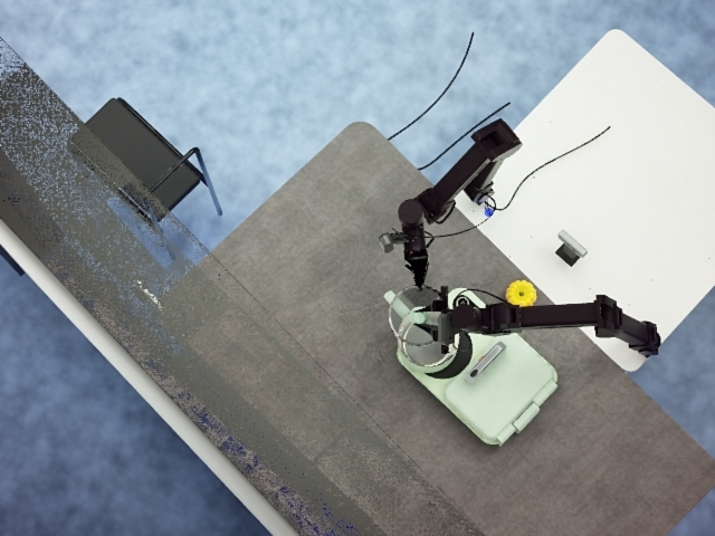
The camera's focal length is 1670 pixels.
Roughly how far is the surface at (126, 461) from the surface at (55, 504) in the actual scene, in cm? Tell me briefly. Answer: Close to 25 cm.
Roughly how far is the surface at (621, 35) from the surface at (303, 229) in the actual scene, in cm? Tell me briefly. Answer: Close to 104 cm.
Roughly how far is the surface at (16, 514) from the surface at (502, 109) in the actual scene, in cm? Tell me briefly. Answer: Close to 199 cm.
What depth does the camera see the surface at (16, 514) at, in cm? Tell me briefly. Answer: The depth is 512 cm.
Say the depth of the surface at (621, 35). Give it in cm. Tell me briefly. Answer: It's 464 cm away.
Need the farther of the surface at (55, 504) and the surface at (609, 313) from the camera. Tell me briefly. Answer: The surface at (55, 504) sits farther back.
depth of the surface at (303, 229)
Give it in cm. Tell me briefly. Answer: Somewhere near 453 cm.
